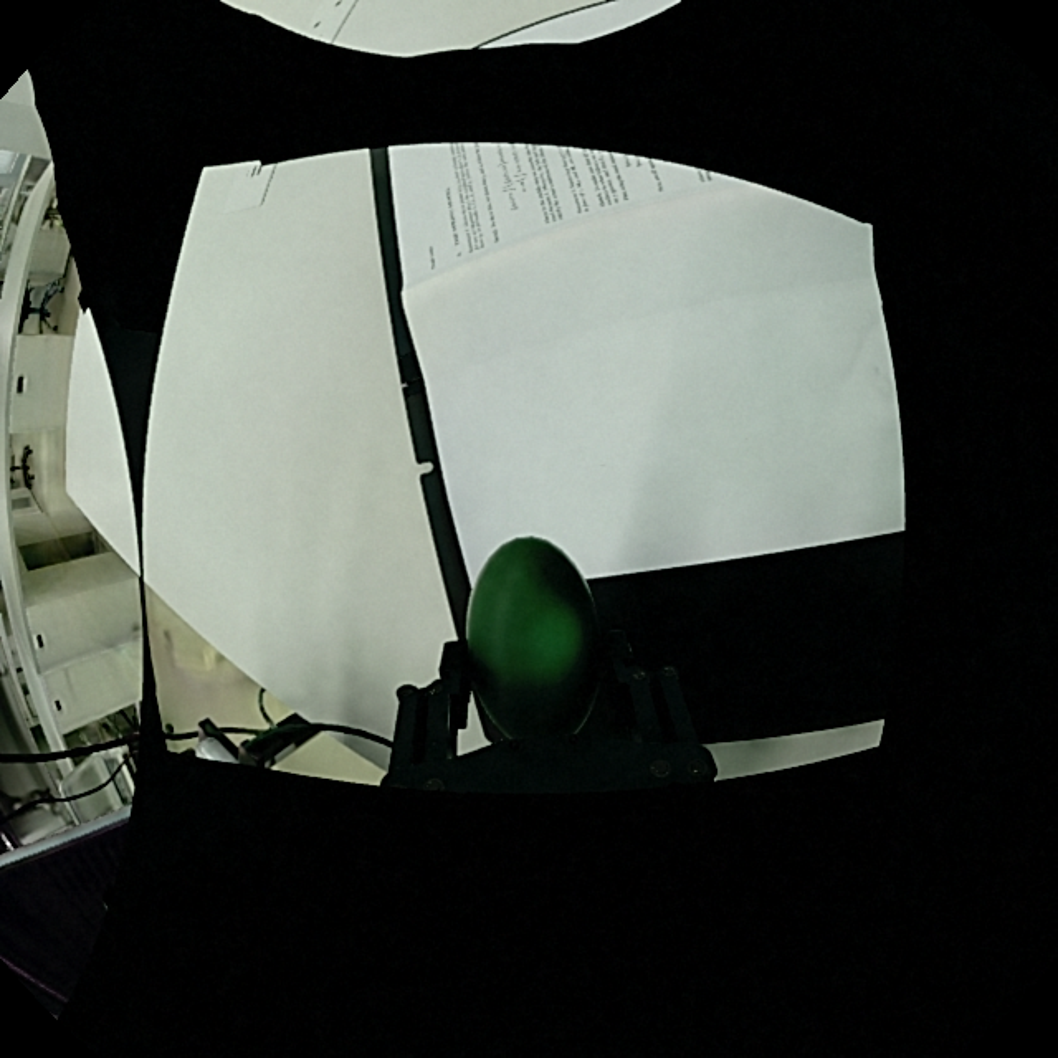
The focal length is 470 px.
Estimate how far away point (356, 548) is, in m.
0.312
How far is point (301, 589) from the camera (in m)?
0.342
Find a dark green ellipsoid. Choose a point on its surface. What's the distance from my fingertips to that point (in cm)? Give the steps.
Where the fingertips would meet: pixel (535, 649), depth ≈ 17.7 cm
Dark green ellipsoid: pixel (554, 629), depth ≈ 15.3 cm
Forward = object depth − fingertip depth = 15.3 − 17.7 = -2.4 cm
Right of the fingertips ≈ 0.6 cm
Down from the fingertips ≈ -1.3 cm
Straight-line distance = √(forward² + right² + down²) = √((-2.4)² + 0.6² + (-1.3)²) = 2.8 cm
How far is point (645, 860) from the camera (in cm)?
1.7
